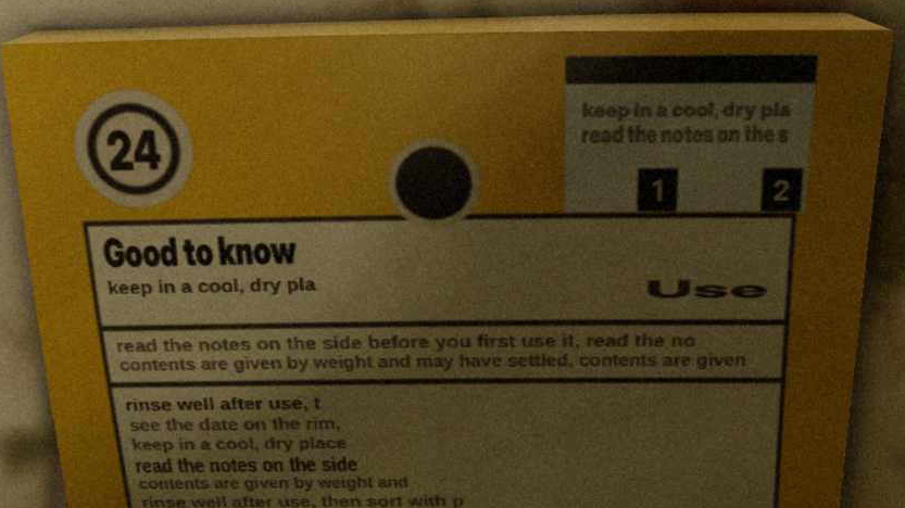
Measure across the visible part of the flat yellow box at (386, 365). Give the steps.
Physical size ≈ 7.8 cm
Edge pixels: (44, 365), (855, 365)
Size in the image = 855 − 44 = 811 px
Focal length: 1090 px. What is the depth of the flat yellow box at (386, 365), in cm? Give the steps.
Distance from the camera = focal length × physical size ÷ size in the image = 1090 × 7.8 ÷ 811 = 10.5 cm
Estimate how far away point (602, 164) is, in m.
0.098
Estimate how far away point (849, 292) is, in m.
0.102
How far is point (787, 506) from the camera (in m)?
0.110
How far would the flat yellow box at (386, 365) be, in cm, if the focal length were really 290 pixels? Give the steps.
Distance from the camera = focal length × physical size ÷ size in the image = 290 × 7.8 ÷ 811 = 2.8 cm
